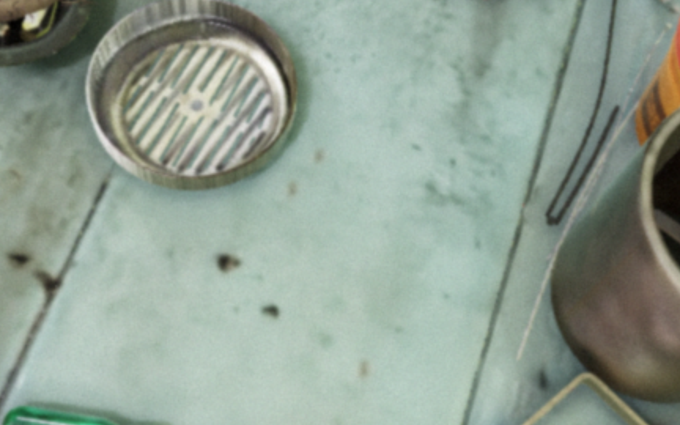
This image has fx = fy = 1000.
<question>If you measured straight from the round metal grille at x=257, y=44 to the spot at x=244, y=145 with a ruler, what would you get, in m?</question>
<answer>0.064 metres</answer>
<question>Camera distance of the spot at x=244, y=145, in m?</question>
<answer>0.571 metres</answer>
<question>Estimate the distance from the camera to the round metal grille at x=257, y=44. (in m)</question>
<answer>0.589 metres</answer>
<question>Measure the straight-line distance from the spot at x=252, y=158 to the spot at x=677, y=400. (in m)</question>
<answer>0.262 metres</answer>
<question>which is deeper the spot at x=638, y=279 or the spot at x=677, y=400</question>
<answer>the spot at x=677, y=400</answer>
